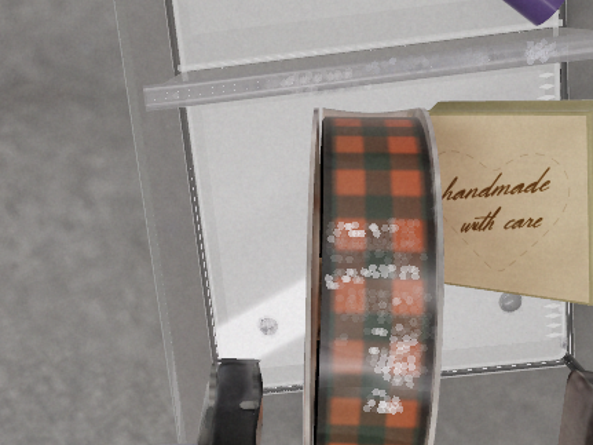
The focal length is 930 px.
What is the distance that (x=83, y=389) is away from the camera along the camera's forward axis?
0.302 meters

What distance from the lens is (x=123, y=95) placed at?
27.9 cm

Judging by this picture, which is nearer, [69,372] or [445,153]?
[445,153]

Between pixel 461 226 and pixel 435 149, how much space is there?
0.196ft

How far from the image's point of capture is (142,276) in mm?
294

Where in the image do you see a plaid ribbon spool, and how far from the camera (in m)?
(361, 161), 0.207 m

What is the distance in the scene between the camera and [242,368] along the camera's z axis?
0.513ft

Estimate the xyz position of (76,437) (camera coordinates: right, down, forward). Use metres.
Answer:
(-0.074, 0.072, 0.306)

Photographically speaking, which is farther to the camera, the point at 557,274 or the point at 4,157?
the point at 4,157

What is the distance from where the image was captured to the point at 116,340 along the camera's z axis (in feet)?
0.982

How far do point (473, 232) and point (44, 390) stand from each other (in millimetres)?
149

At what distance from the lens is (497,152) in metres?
0.251

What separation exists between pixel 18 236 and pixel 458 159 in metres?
0.137

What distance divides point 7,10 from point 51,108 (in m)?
0.031

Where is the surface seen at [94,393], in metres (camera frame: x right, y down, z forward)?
(-0.067, 0.057, 0.303)

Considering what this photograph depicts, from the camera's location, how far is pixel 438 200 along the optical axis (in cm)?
19.9

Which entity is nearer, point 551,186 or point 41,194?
point 551,186

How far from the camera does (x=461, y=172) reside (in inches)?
10.20
